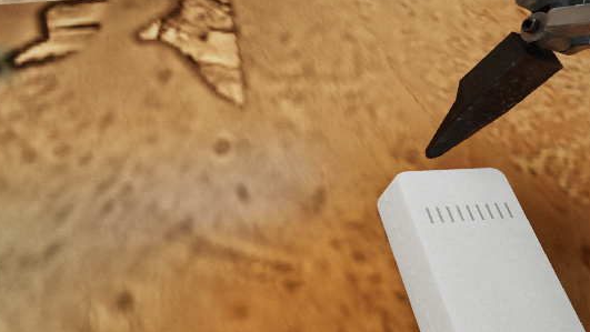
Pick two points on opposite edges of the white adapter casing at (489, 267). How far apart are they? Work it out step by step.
Real span ≈ 5.5 cm
Opposite edges: (407, 296), (543, 249)
Span in pixels = √((543 − 407)² + (296 − 249)²) = 144 px
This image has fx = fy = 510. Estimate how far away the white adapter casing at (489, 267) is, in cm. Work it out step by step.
Depth = focal length × real span / span in pixels = 510 × 5.5 / 144 = 19.5 cm
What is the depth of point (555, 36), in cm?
16.8
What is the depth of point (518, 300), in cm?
18.2
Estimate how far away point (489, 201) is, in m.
0.205
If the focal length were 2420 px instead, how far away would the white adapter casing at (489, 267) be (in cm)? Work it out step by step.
Depth = focal length × real span / span in pixels = 2420 × 5.5 / 144 = 92.4 cm
